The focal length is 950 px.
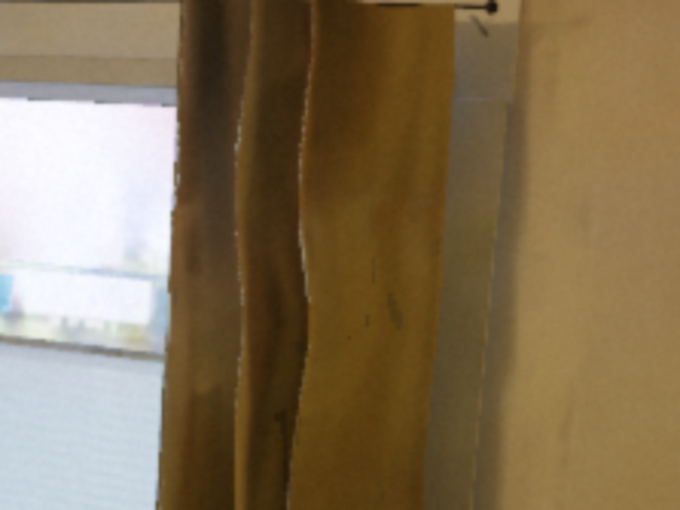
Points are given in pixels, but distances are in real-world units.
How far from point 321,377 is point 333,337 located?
69 mm

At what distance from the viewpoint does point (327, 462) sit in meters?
1.589

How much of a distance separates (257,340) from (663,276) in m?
0.704

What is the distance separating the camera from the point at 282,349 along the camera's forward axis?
1626mm

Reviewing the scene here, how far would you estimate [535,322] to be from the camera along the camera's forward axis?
170.0 cm

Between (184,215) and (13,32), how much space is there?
68.8 cm

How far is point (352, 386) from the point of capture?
160.9 centimetres

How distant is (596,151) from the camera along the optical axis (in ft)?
5.453

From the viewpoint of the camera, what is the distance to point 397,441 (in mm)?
1600

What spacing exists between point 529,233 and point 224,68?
60.9 centimetres

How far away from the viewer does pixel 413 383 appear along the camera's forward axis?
1.589m

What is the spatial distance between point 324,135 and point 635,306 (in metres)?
0.616

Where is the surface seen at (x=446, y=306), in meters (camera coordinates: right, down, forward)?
(0.196, 0.095, 1.734)

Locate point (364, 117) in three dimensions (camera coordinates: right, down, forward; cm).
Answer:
(4.1, -22.7, 159.2)

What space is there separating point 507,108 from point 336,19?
0.360 metres

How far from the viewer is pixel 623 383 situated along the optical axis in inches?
65.12

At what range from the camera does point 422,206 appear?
157.0cm

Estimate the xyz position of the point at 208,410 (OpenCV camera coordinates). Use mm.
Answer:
(-228, 273, 1668)
